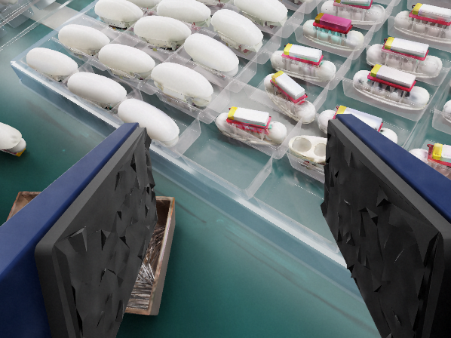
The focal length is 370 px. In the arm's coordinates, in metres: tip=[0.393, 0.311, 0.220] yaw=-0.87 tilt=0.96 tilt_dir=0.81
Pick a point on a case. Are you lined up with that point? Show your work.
Case: at (168, 73)
Going straight down, the gripper lands at: (285, 317)
Offset right in the image ≈ -0.073 m
Offset up in the image ≈ 0.186 m
Image right, in the arm's axes = (cos(yaw), sin(yaw)) = (cos(-0.87), sin(-0.87)) = (0.645, -0.764)
Image up, in the arm's axes = (-sin(yaw), cos(yaw)) = (0.764, 0.645)
Move = offset right × image right + offset up × image up = -0.073 × (0.645, -0.764) + 0.186 × (0.764, 0.645) = (0.095, 0.176) m
New position = tip + move = (0.393, 0.311) + (0.095, 0.176) = (0.488, 0.487) m
Length of the move = √(0.095² + 0.176²) = 0.200 m
Lined up (within 0.02 m)? 0.200 ≥ 0.02, so no
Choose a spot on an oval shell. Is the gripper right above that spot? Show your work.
Oval shell: at (3, 132)
Going straight down, the gripper lands at: (285, 317)
Offset right in the image ≈ -0.229 m
Offset up in the image ≈ 0.161 m
Image right, in the arm's axes = (cos(yaw), sin(yaw)) = (cos(-0.87), sin(-0.87)) = (0.645, -0.764)
Image up, in the arm's axes = (-sin(yaw), cos(yaw)) = (0.764, 0.645)
Move = offset right × image right + offset up × image up = -0.229 × (0.645, -0.764) + 0.161 × (0.764, 0.645) = (-0.025, 0.279) m
New position = tip + move = (0.393, 0.311) + (-0.025, 0.279) = (0.368, 0.590) m
Length of the move = √((-0.025)² + 0.279²) = 0.280 m
Lined up (within 0.02 m)? 0.280 ≥ 0.02, so no
